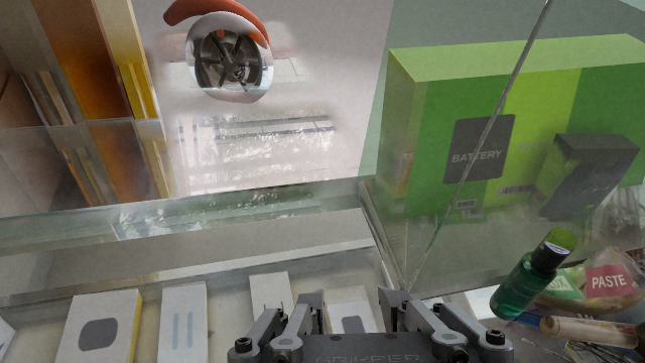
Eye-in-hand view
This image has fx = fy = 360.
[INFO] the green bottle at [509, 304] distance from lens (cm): 38.3
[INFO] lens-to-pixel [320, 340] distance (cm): 13.1
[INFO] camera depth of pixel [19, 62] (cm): 100.3
